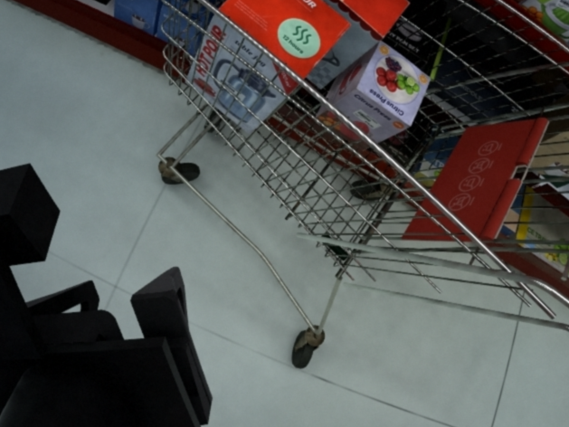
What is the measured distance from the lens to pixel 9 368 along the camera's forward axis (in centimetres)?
17.3

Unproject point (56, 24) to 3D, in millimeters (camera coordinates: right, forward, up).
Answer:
(-687, 1249, 559)

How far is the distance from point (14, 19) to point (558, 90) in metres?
1.581

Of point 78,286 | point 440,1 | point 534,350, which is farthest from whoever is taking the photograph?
point 534,350

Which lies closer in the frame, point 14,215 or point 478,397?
point 14,215

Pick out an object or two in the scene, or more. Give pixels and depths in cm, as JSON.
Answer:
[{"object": "wire shopping cart", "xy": [459, 202], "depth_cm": 68.7}]

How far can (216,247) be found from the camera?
123.1 centimetres

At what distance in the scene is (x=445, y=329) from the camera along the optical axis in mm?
1373

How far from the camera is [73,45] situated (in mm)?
1251

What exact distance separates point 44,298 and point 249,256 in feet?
3.369

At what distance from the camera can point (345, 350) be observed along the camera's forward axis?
1.260 m

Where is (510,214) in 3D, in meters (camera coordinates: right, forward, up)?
(0.683, 1.340, 0.002)

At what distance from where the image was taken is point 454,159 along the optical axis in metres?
0.782

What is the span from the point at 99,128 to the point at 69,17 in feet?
1.140

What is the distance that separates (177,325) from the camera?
0.196m

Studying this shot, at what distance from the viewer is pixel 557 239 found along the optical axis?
141.2 cm

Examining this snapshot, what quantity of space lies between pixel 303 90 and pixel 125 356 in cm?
111.1

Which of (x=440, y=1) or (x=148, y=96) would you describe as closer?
(x=440, y=1)
